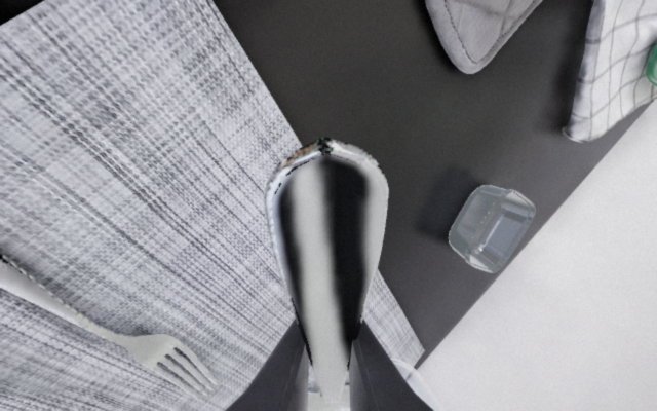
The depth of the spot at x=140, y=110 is 17.0 cm.
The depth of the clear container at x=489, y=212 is 33.5 cm.
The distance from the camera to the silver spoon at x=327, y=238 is 4.5 cm.
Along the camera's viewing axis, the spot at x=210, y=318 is 24.7 cm out.
